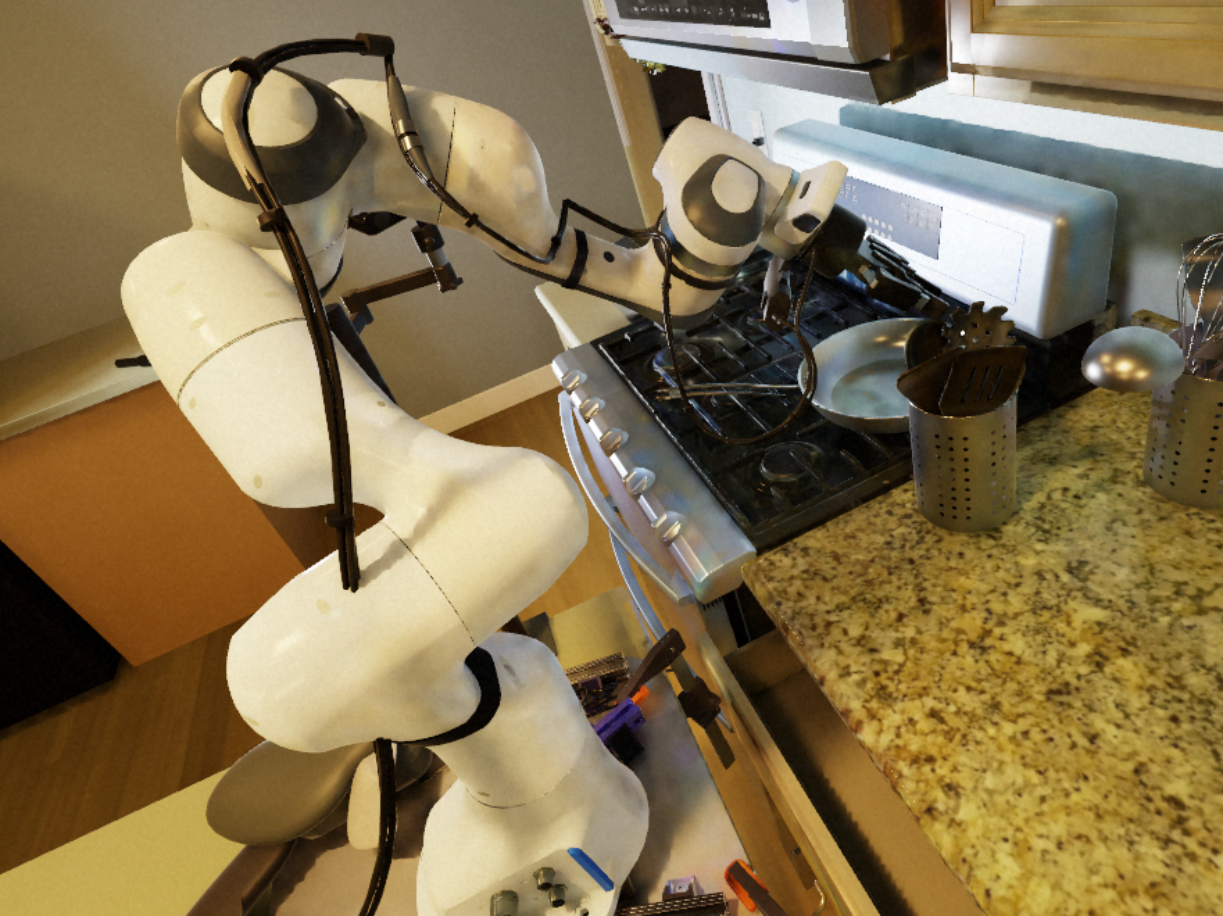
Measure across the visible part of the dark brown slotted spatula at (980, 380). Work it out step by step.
Real span ~ 7.6 cm
Edge pixels: (946, 380), (1018, 380)
Span in the image = 1018 - 946 = 72 px
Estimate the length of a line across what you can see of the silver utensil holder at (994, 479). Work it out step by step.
Real span ~ 11.5 cm
Edge pixels: (913, 468), (1015, 459)
Span in the image = sqrt((1015 - 913)**2 + (468 - 459)**2) = 102 px
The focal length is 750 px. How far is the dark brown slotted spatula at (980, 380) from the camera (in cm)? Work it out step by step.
Distance = focal length * real span / span in the image = 750 * 7.6 / 72 = 79.2 cm
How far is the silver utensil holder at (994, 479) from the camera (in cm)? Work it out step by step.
Distance = focal length * real span / span in the image = 750 * 11.5 / 102 = 84.6 cm
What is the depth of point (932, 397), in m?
0.83
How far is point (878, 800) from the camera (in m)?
0.85
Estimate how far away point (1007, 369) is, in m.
0.76
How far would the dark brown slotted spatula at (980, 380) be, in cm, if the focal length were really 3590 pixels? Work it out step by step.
Distance = focal length * real span / span in the image = 3590 * 7.6 / 72 = 378.9 cm
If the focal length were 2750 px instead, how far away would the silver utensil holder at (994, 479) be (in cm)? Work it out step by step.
Distance = focal length * real span / span in the image = 2750 * 11.5 / 102 = 310.0 cm
